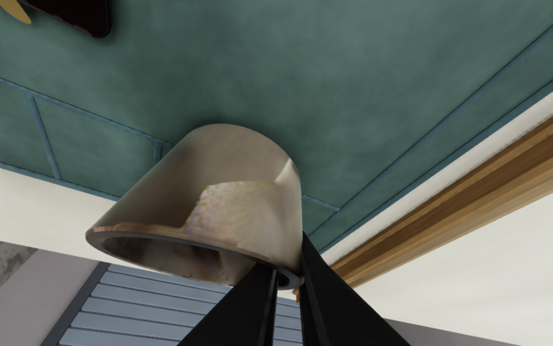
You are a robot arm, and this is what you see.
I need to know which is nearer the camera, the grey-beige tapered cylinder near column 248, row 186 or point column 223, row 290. grey-beige tapered cylinder near column 248, row 186
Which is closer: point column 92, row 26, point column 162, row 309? point column 92, row 26
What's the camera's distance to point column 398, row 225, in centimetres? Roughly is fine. 17
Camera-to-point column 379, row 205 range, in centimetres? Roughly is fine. 16
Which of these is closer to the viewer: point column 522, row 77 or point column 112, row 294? point column 522, row 77
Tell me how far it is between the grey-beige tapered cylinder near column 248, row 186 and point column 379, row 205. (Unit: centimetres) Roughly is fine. 12
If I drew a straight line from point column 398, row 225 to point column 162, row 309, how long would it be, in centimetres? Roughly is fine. 167
